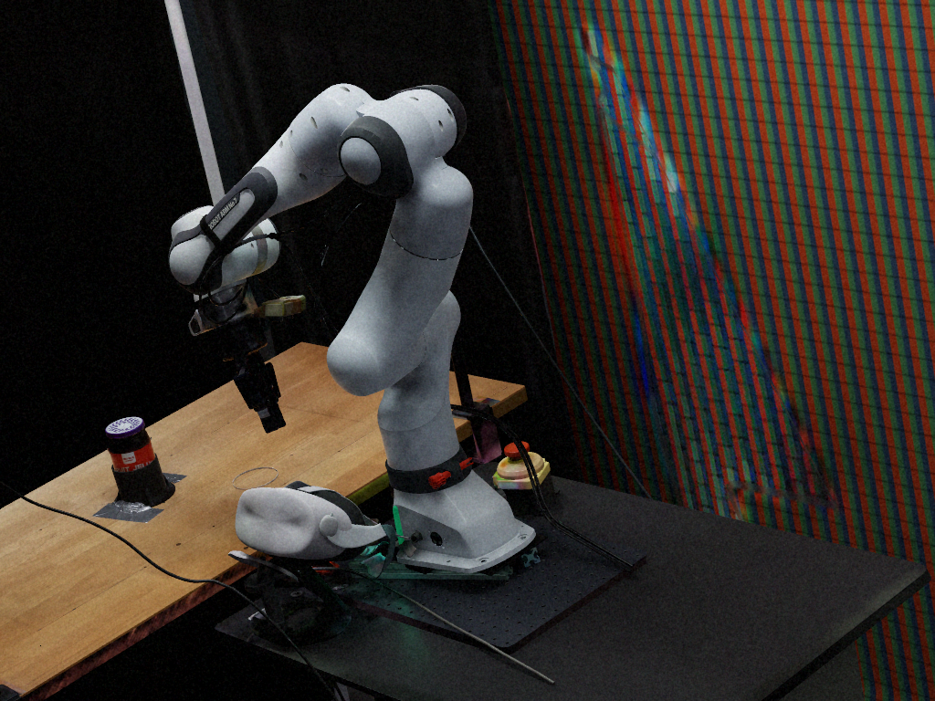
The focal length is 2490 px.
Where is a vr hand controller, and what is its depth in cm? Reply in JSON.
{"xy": [267, 594], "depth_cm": 366.0}
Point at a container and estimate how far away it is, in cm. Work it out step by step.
Pixel: (126, 447)
Edge pixels: (111, 457), (152, 445)
Size in the image = sqrt((152 - 111)**2 + (457 - 445)**2) = 43 px
True size ~ 7.1 cm
Distance = focal length * true size / size in the image = 2490 * 7.1 / 43 = 411.1 cm
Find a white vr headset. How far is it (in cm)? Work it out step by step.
Pixel: (333, 538)
Edge pixels: (237, 507), (415, 546)
Size in the image = sqrt((415 - 237)**2 + (546 - 507)**2) = 182 px
True size ~ 27.8 cm
Distance = focal length * true size / size in the image = 2490 * 27.8 / 182 = 380.3 cm
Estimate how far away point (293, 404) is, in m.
4.474
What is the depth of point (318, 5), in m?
4.353
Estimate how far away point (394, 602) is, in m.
3.691
